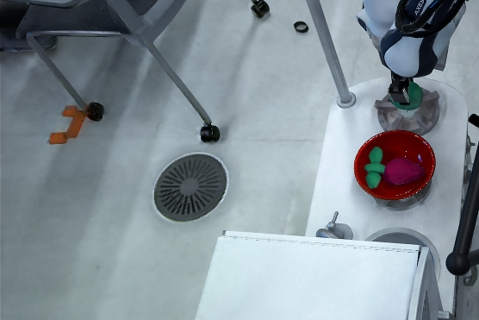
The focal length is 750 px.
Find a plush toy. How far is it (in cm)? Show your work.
Pixel: (400, 177)
Endpoints: (367, 164), (411, 182)
Size in pixels = √((411 − 367)² + (182 − 164)²) = 48 px
Physical size ≈ 9.4 cm
Depth = focal length × physical size / size in pixels = 750 × 9.4 / 48 = 146.9 cm
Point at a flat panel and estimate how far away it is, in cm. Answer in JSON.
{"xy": [424, 297], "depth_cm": 98.3}
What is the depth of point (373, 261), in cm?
103.1
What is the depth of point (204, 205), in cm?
214.1
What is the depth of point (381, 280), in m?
1.012
